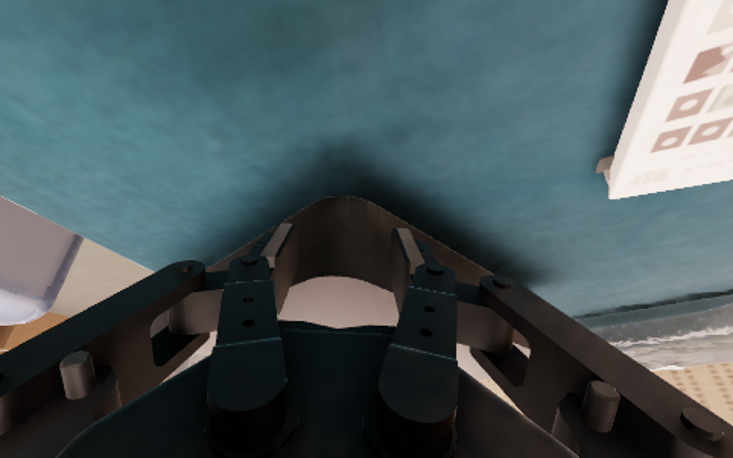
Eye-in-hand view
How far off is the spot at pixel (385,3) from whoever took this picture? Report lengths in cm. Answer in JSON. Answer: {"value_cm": 11.4}
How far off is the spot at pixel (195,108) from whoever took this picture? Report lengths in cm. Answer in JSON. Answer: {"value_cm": 14.9}
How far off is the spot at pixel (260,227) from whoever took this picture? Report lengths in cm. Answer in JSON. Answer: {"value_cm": 24.8}
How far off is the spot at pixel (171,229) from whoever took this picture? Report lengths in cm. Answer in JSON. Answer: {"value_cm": 24.6}
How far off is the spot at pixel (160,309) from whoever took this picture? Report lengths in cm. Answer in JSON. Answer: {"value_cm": 8.8}
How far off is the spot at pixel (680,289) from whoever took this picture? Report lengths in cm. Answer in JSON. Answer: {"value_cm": 37.7}
